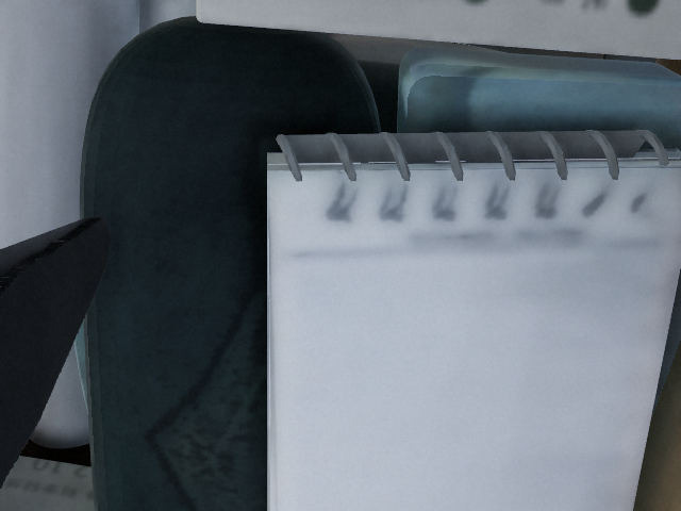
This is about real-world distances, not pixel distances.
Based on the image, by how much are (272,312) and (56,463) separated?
161 millimetres

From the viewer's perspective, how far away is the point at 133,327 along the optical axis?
146 mm

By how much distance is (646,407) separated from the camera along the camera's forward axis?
0.473 feet

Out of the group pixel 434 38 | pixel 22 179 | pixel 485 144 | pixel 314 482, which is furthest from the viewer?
pixel 22 179

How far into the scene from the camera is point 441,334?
0.134 metres

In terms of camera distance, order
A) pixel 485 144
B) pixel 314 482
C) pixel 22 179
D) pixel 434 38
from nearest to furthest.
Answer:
pixel 434 38
pixel 485 144
pixel 314 482
pixel 22 179

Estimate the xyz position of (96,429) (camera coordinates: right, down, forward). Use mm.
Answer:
(-51, 36, 162)

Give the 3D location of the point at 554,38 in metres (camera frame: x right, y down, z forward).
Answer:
(0.028, -0.029, 0.103)

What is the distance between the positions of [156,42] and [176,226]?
0.104 ft

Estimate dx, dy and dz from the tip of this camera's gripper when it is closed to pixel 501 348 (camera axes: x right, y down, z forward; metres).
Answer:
(0.017, 0.023, 0.000)

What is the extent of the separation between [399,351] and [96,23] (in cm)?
11.0

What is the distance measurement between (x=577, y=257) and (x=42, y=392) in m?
0.085

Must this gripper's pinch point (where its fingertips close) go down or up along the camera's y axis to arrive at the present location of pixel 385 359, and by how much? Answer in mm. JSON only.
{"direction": "down", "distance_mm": 25}

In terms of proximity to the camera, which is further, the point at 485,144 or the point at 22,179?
the point at 22,179

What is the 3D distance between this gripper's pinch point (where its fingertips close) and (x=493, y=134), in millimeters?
22

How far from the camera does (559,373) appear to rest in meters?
0.140

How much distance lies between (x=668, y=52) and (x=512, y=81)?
0.111ft

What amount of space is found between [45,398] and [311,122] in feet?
0.203

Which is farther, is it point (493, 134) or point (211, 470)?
point (211, 470)

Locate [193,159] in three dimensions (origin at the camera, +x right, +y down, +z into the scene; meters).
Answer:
(-0.025, -0.016, 0.133)

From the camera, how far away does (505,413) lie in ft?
0.467

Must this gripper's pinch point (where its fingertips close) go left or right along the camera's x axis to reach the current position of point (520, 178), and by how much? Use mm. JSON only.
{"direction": "right", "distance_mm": 17}

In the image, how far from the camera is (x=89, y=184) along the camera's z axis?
140 millimetres

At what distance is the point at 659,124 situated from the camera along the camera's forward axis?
134 mm

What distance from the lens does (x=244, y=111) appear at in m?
0.132

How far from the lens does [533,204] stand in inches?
4.95
